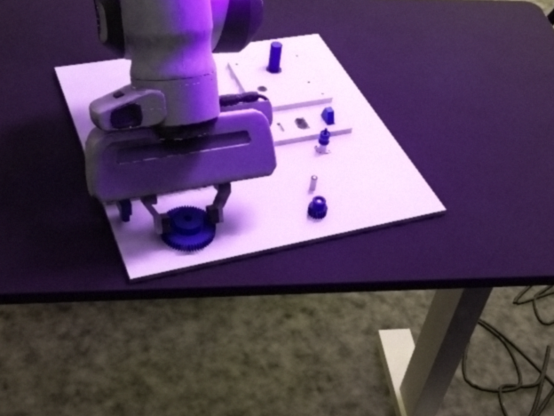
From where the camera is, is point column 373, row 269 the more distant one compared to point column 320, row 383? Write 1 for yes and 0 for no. 0
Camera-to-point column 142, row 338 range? 1.74 metres
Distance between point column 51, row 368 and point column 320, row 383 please 0.54 metres
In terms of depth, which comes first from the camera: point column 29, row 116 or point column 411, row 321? point column 29, row 116
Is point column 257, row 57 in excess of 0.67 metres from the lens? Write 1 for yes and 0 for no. 1
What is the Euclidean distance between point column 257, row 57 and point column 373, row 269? 0.39 metres
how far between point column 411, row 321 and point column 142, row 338 0.59 metres
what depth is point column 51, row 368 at 1.66 metres
